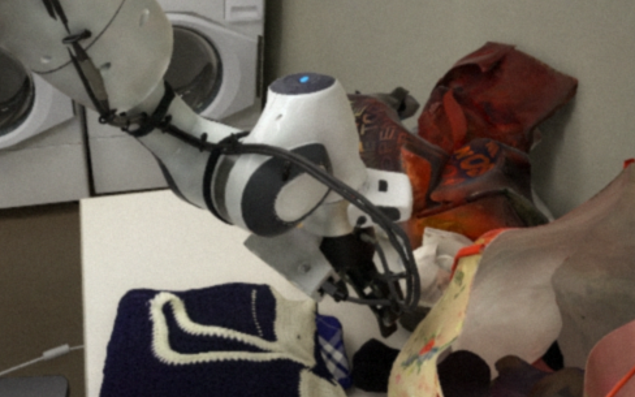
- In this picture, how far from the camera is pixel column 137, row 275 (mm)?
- ~1063 millimetres.
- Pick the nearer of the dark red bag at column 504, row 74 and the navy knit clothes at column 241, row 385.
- The navy knit clothes.
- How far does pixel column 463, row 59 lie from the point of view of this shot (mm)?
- ~1199 millimetres.
